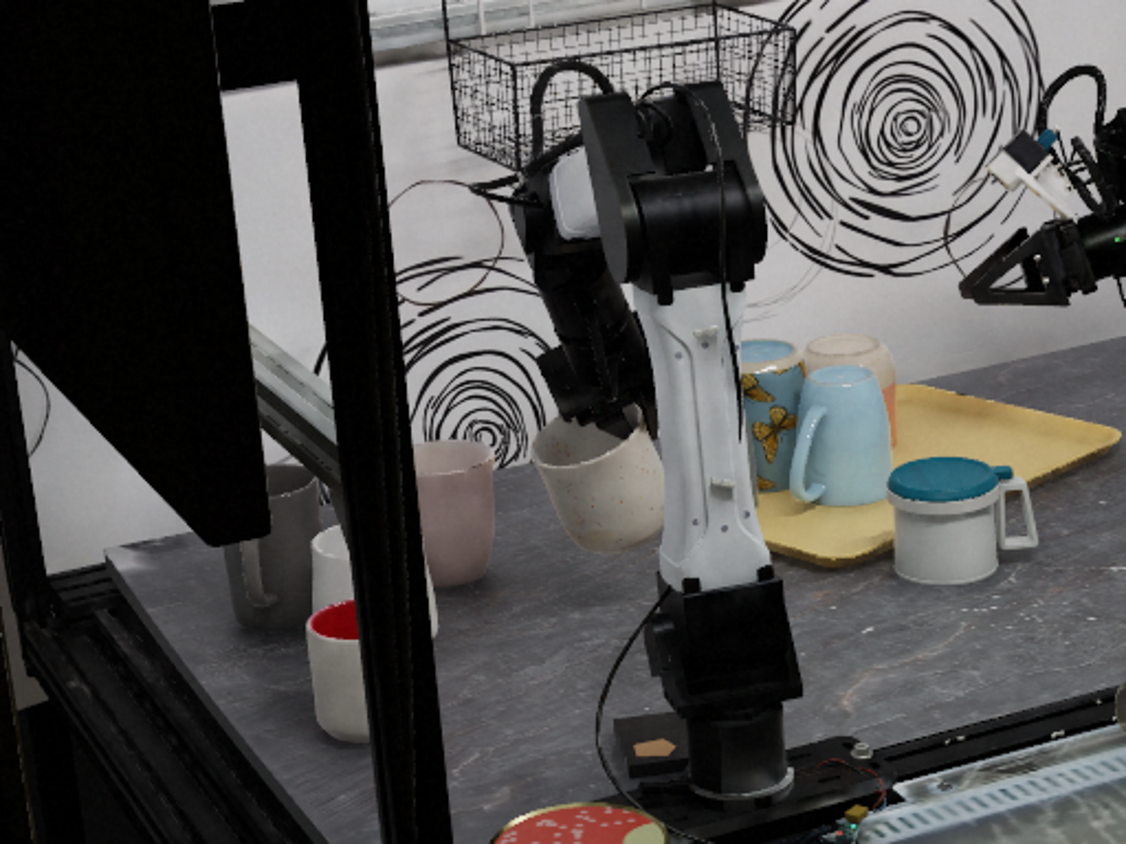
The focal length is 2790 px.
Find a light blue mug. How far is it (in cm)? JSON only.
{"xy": [852, 398], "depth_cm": 233.4}
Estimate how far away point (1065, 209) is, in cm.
237.7
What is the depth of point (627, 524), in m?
2.126
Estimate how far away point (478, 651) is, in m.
2.128
